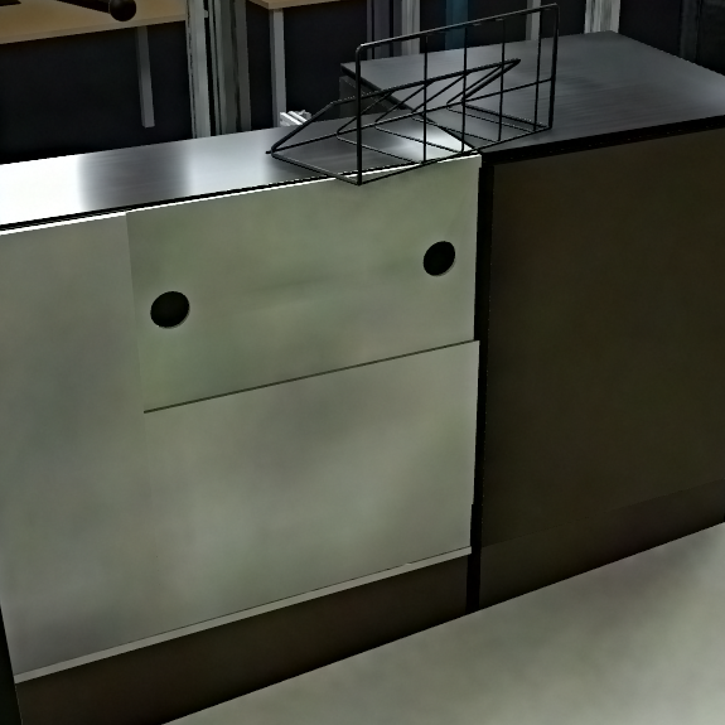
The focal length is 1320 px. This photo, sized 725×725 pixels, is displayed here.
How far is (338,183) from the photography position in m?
0.982

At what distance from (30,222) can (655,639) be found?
0.632m

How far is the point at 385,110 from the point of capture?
116.9 centimetres

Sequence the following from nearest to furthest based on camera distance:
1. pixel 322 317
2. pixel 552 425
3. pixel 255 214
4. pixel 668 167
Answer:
pixel 255 214
pixel 322 317
pixel 668 167
pixel 552 425

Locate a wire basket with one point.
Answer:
(513, 62)

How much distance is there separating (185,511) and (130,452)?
7.6 centimetres

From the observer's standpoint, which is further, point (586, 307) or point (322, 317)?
point (586, 307)

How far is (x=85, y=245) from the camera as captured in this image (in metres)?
0.916

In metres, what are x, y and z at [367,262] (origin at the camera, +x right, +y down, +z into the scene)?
(0.004, -0.077, 1.023)

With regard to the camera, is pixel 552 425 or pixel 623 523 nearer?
pixel 552 425

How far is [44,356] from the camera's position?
94.0cm

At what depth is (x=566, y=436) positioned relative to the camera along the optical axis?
118.9 cm

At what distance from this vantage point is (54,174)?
98.3cm

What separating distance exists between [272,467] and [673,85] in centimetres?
49.7

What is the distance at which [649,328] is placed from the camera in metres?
1.174

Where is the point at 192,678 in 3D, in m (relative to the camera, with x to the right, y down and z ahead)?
(-0.144, 0.267, 1.130)

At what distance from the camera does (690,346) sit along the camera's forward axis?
120.4 centimetres

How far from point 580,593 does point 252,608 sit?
30.1cm
